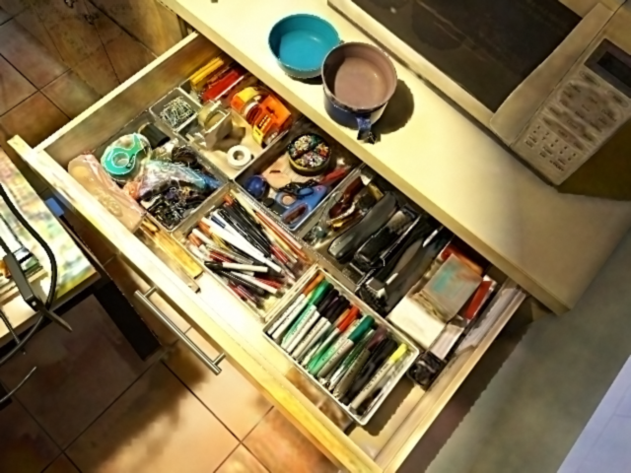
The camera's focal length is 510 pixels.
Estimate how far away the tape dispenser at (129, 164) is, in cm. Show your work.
True size: about 6.1 cm
Opposite edges: (117, 146), (136, 174)
Size in pixels = sqrt((136 - 117)^2 + (174 - 146)^2) = 34 px
Depth = focal length * true size / size in pixels = 510 * 6.1 / 34 = 91.5 cm
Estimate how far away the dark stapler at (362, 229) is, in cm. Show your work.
True size: about 16.0 cm
Opposite edges: (332, 256), (397, 199)
Size in pixels = sqrt((397 - 332)^2 + (256 - 199)^2) = 86 px
Depth = focal length * true size / size in pixels = 510 * 16.0 / 86 = 94.9 cm
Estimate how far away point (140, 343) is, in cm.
146.9
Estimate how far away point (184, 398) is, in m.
1.528
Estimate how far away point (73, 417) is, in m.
1.488
